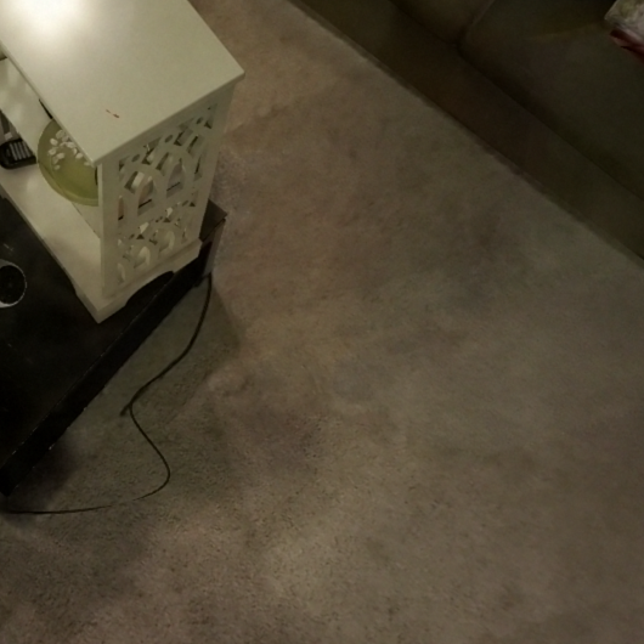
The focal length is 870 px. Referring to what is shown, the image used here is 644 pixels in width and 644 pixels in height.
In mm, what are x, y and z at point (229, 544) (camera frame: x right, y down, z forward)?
(-226, 542, 2120)

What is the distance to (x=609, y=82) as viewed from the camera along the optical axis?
2.305 metres

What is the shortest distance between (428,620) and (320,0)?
1732mm

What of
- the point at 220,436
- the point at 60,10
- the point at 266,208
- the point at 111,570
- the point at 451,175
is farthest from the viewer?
the point at 451,175

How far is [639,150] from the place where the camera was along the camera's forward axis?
89.67 inches

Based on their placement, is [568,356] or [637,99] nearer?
[637,99]

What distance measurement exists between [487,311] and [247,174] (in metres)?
0.779

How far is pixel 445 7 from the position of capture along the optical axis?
89.05 inches

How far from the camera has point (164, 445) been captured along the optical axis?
2155 millimetres

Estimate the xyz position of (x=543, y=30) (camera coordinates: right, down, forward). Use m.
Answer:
(0.590, -0.774, 2.305)

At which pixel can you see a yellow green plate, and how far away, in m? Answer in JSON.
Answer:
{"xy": [73, 190], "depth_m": 1.467}

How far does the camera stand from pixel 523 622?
7.313 feet

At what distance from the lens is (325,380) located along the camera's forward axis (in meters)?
2.296

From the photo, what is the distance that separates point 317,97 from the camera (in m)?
2.538

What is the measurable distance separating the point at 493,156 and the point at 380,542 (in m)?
1.193

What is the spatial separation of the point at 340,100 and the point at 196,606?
1.458 metres

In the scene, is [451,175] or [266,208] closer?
[266,208]

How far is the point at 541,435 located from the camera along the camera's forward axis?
238.8 cm
